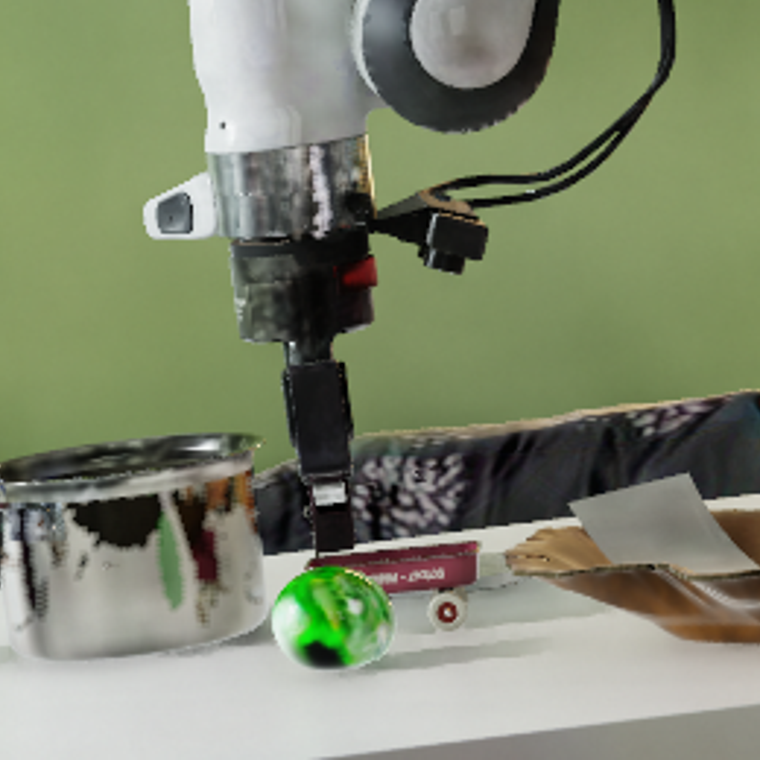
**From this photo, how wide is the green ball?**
I'd estimate 0.2 feet.

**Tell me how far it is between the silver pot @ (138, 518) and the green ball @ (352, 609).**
Roughly 0.6 feet.

